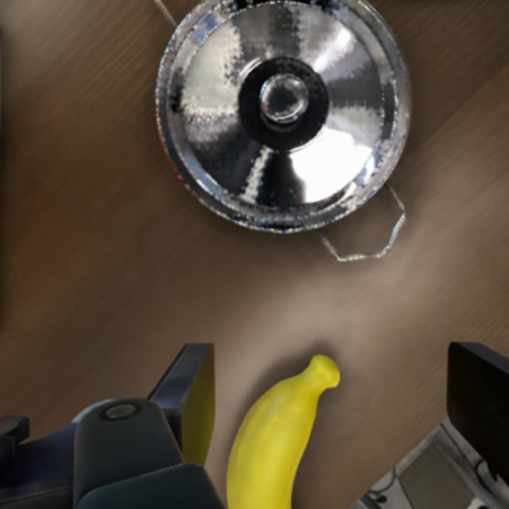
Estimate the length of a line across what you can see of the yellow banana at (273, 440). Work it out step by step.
Actual span ~ 3.1 cm
Endpoints: (238, 431), (304, 449)
Apparent span = sqrt((304 - 238)**2 + (449 - 431)**2) = 68 px
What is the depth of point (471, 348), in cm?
9.2
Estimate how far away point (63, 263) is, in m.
0.179
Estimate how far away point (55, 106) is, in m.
0.175
